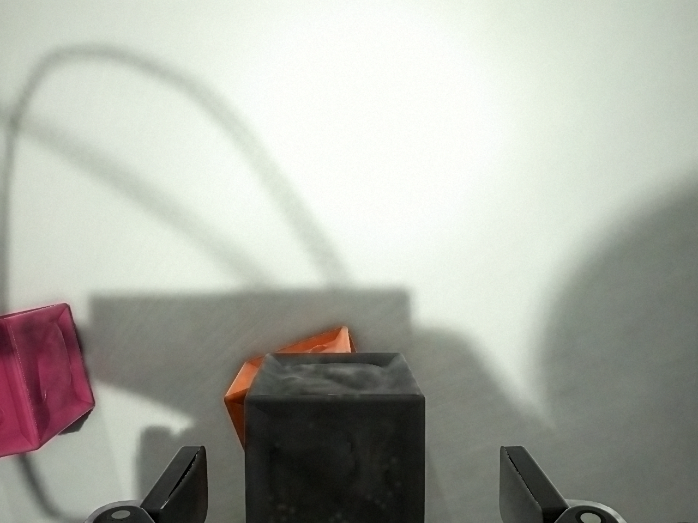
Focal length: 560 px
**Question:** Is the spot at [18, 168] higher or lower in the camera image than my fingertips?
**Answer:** Higher

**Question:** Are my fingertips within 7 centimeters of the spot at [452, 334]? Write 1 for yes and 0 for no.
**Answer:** 0

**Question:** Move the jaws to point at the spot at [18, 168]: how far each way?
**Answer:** Left: 15.7 centimeters, up: 9.7 centimeters

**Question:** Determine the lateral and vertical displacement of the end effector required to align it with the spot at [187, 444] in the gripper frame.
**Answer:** Left: 8.1 centimeters, down: 3.8 centimeters

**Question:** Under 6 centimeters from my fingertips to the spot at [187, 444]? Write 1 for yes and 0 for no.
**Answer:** 0

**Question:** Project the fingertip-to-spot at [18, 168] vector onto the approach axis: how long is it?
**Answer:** About 9.6 centimeters

